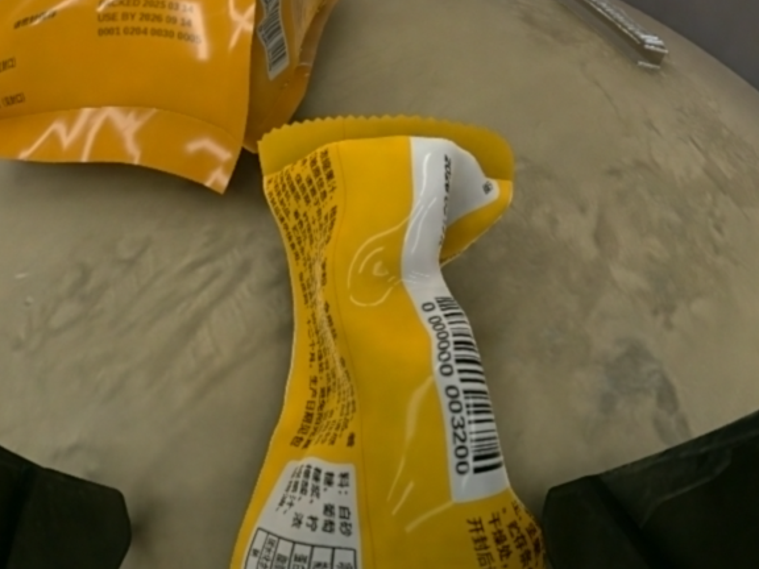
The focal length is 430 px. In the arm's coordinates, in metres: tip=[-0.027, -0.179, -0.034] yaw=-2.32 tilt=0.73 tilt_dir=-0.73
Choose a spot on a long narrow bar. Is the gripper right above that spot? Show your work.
Long narrow bar: at (609, 15)
Going straight down, the gripper lands at: (338, 488)
Error right in the picture ≈ 0.163 m
Error up in the picture ≈ 0.235 m
Picture right, in the arm's axes = (cos(yaw), sin(yaw)) = (cos(-2.32), sin(-2.32)) = (-0.681, -0.732)
Picture up, in the arm's axes = (-sin(yaw), cos(yaw)) = (0.732, -0.681)
Move = error right × picture right + error up × picture up = 0.163 × (-0.681, -0.732) + 0.235 × (0.732, -0.681) = (0.061, -0.279) m
New position = tip + move = (-0.027, -0.179) + (0.061, -0.279) = (0.034, -0.458) m
Length of the move = √(0.061² + (-0.279)²) = 0.286 m
Lined up (within 0.02 m)? 0.286 ≥ 0.02, so no
